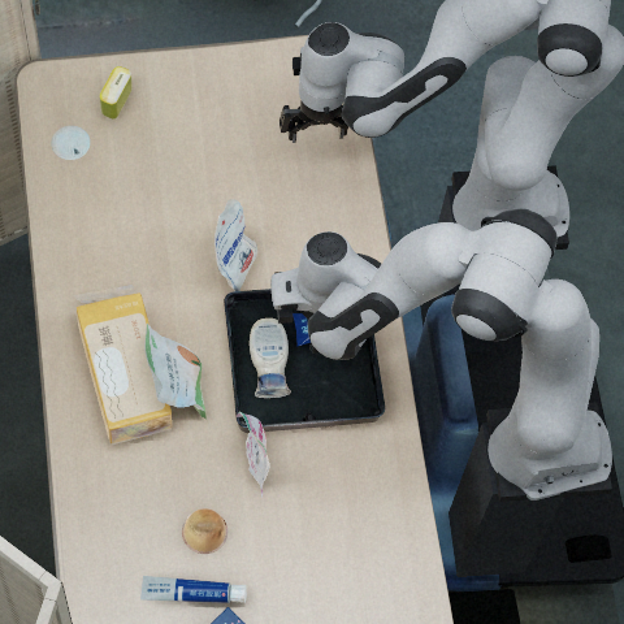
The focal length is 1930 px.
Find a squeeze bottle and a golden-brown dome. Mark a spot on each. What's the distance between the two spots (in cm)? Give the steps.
Squeeze bottle: pixel (272, 334), depth ≈ 359.5 cm
Golden-brown dome: pixel (199, 529), depth ≈ 342.8 cm
Offset across the image ≈ 36.9 cm
Depth offset = 359.5 - 342.8 = 16.7 cm
Straight-line distance = sqrt(offset across the image^2 + depth offset^2) = sqrt(36.9^2 + 16.7^2) = 40.5 cm
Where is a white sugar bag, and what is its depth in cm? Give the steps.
Location: (234, 251)
Opposite edges: (235, 200), (235, 290)
Size in pixels = 290 - 200 = 90 px
True size ≈ 17.7 cm
Depth = focal length * true size / size in pixels = 1930 * 17.7 / 90 = 379.6 cm
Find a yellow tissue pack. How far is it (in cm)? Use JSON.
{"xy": [128, 372], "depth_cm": 352.9}
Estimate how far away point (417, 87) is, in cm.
325.2
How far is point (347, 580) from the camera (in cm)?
344.9
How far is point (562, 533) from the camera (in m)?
4.181
